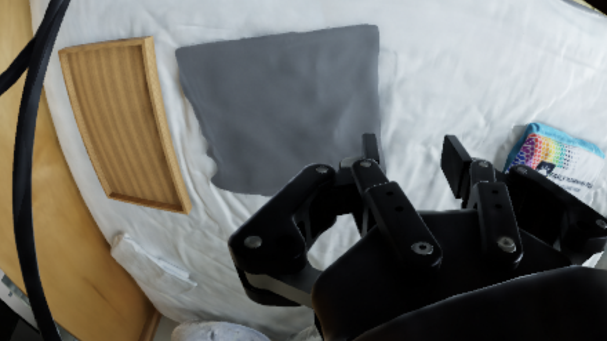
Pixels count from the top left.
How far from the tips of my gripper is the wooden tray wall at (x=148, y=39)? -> Approximately 42.5 cm.
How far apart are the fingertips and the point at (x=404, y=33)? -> About 26.7 cm straight-line.
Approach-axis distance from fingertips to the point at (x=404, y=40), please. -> Roughly 26.1 cm ahead of the tips.
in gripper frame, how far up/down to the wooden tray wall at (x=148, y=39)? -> It's 7.1 cm up.
